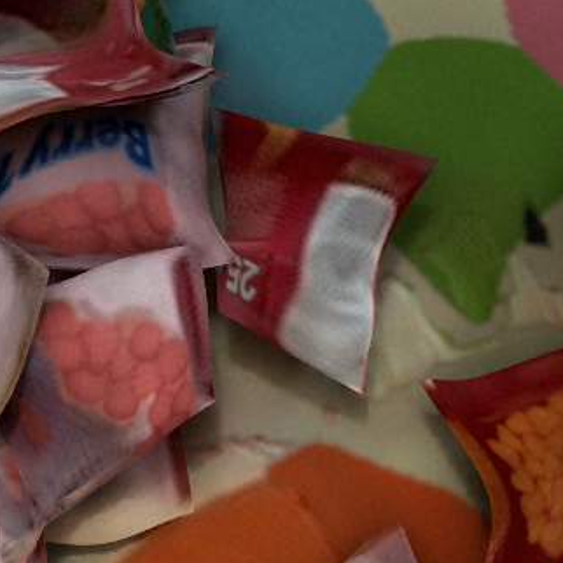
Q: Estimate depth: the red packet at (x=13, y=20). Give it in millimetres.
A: 378 millimetres
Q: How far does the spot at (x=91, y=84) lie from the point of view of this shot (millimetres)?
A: 359 millimetres
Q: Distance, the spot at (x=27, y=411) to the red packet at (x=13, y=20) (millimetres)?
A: 139 millimetres
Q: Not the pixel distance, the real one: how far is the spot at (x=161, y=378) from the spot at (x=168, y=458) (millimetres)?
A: 34 millimetres
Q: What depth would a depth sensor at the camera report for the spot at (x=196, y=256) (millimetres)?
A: 353 millimetres
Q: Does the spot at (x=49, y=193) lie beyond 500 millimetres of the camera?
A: no
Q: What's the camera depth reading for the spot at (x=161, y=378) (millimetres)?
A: 334 millimetres
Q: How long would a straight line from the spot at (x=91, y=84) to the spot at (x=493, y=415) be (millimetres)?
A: 169 millimetres
